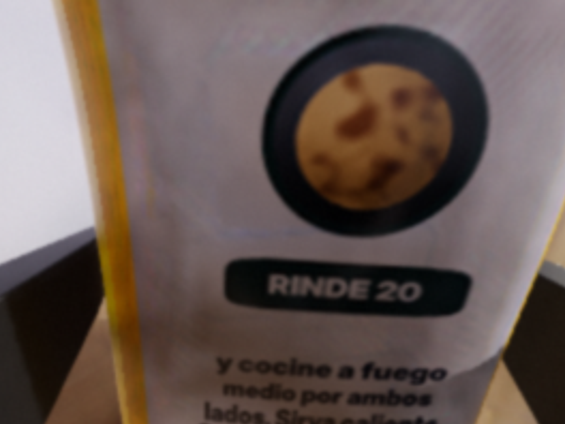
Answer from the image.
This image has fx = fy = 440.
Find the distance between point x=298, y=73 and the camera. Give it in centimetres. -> roughly 5.0 cm
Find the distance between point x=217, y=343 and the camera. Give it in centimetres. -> roughly 7.1 cm
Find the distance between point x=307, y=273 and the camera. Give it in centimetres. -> roughly 6.5 cm
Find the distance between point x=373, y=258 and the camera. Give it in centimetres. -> roughly 6.4 cm
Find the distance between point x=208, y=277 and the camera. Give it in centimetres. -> roughly 6.4 cm
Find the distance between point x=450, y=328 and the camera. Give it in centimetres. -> roughly 7.1 cm
